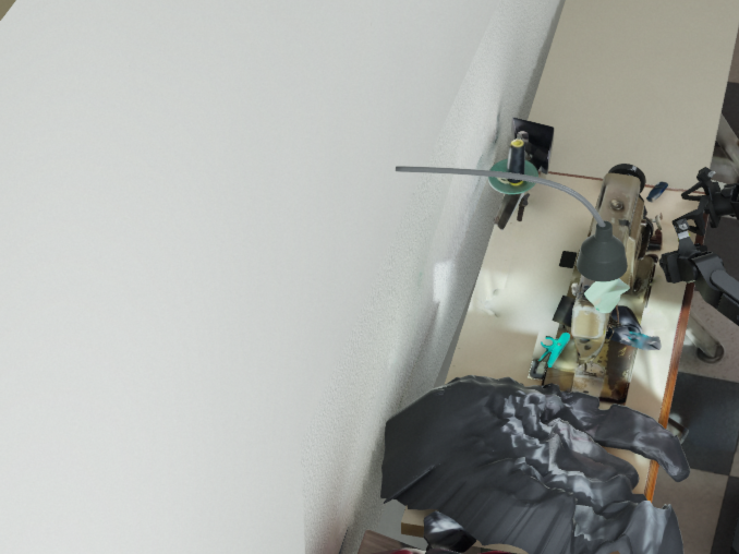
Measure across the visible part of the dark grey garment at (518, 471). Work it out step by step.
Real size ≈ 65.7 cm
Edge pixels: (384, 430), (677, 521)
Size in the image = √((677 − 384)² + (521 − 430)²) = 307 px
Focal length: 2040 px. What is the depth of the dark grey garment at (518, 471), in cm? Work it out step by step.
Depth = focal length × real size / size in the image = 2040 × 65.7 / 307 = 436.6 cm
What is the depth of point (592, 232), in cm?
452.9
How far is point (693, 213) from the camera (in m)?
4.77
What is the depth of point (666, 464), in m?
4.32
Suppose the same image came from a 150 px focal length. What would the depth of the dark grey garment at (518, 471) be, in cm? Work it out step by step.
Depth = focal length × real size / size in the image = 150 × 65.7 / 307 = 32.1 cm
